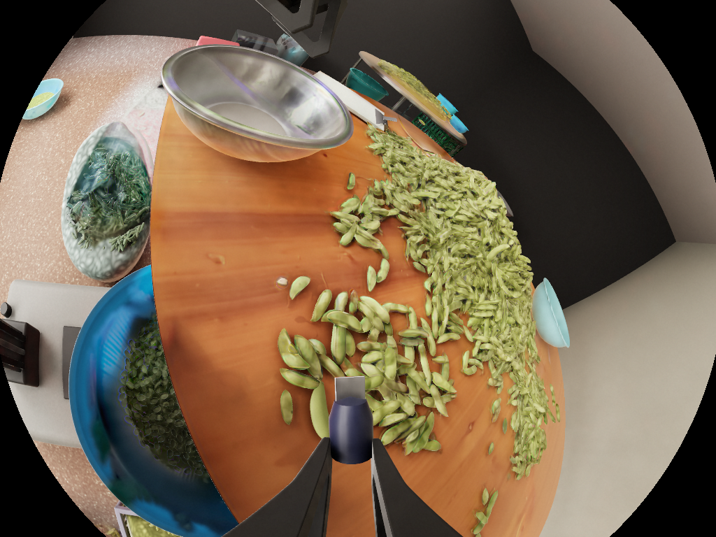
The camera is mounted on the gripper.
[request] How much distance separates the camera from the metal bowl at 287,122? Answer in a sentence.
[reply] From where the picture was taken, the metal bowl at 287,122 is about 32.3 cm away.
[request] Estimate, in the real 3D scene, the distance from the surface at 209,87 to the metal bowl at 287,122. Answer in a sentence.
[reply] From the surface at 209,87 to the metal bowl at 287,122 it is 13.1 cm.
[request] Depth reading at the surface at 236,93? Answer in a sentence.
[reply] The distance between the lens and the surface at 236,93 is 28.0 cm.
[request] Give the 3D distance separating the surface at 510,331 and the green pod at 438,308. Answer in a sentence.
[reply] The Euclidean distance from the surface at 510,331 to the green pod at 438,308 measures 19.0 cm.
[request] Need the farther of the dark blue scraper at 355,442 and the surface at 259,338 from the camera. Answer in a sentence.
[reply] Between the dark blue scraper at 355,442 and the surface at 259,338, the more distant from the lens is the surface at 259,338.
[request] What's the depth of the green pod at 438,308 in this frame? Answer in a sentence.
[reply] Along the camera's viewing axis, the green pod at 438,308 is 32.0 cm out.
